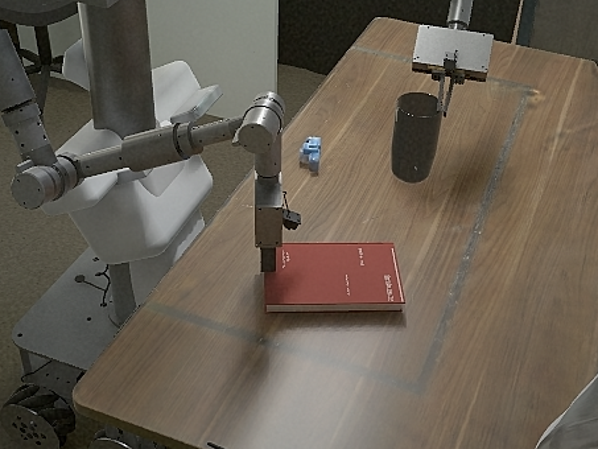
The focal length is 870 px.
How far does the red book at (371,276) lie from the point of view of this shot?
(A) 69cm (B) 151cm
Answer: B
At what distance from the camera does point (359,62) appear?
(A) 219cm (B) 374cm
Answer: A
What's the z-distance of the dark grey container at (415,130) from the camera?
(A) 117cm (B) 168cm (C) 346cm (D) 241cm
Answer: B
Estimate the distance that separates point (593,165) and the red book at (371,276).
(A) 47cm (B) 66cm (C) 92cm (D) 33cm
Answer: B
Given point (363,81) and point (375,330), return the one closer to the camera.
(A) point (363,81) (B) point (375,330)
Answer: B
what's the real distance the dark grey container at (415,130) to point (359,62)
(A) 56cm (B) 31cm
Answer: A
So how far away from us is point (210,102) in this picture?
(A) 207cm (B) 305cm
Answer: A
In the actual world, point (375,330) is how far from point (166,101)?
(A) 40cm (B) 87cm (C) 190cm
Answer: B
